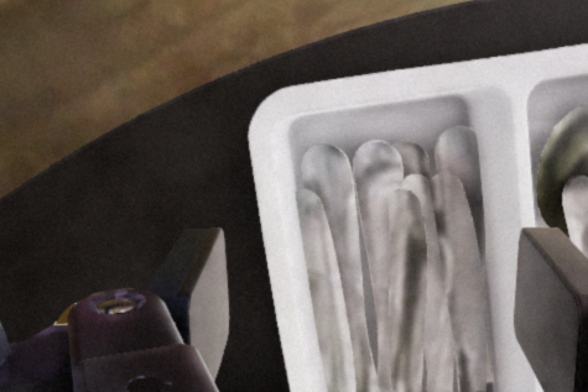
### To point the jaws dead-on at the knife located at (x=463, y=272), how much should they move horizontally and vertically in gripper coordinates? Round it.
5 centimetres to the right and 6 centimetres down

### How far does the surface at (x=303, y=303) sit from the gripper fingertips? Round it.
16 centimetres

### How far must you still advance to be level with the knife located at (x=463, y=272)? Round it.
16 centimetres

